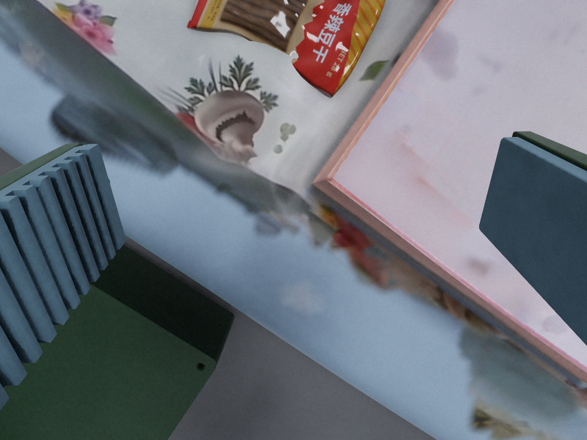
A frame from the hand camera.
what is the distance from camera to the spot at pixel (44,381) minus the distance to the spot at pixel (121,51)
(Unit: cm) 27.1
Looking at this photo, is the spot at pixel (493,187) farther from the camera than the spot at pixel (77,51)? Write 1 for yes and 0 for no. 0
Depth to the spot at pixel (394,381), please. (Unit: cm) 30.5
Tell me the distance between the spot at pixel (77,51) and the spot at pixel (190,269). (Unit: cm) 18.5
